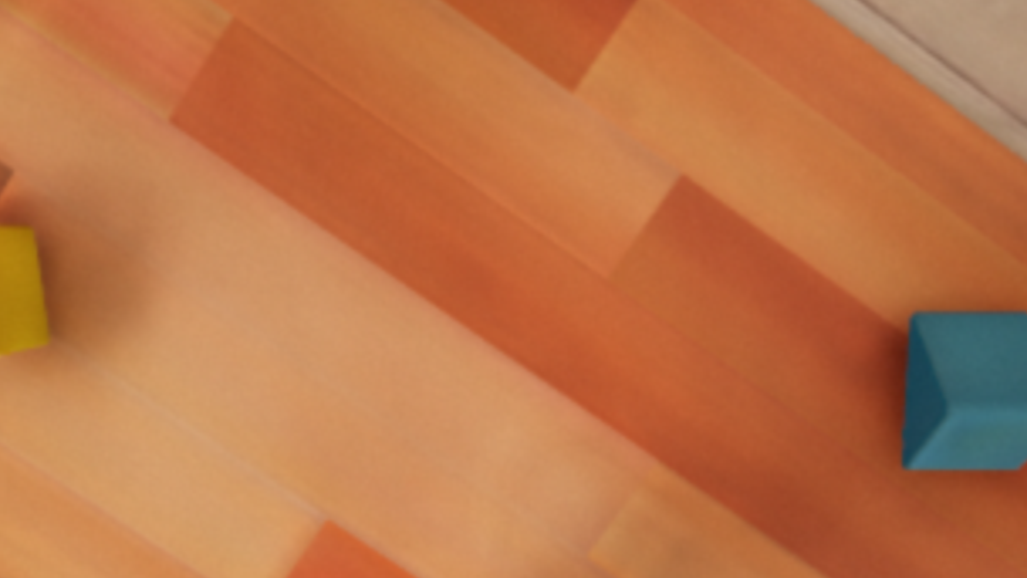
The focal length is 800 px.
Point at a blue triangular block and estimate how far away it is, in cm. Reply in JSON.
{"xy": [1005, 403], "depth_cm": 17.6}
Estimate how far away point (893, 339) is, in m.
0.19
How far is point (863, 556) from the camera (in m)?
0.20
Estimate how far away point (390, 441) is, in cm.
19.8
